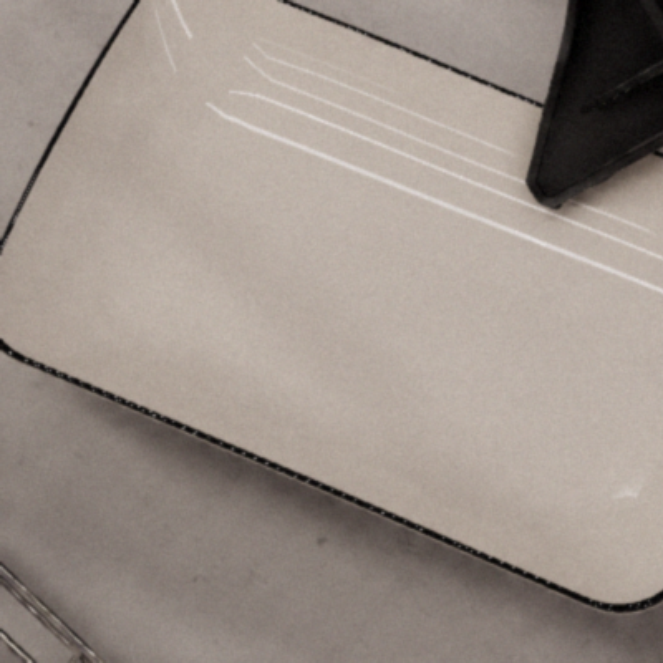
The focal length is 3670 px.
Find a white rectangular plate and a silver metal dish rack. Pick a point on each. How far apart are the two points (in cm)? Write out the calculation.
White rectangular plate: at (388, 199), depth ≈ 125.7 cm
Silver metal dish rack: at (29, 602), depth ≈ 124.7 cm
Difference across the image ≈ 18.4 cm
Depth difference = 125.7 - 124.7 = 1.0 cm
Distance = √(difference across the image² + depth difference²) = √(18.4² + 1.0²) = 18.4 cm
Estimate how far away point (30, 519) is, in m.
1.306
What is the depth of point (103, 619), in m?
1.298
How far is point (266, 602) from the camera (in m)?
1.300
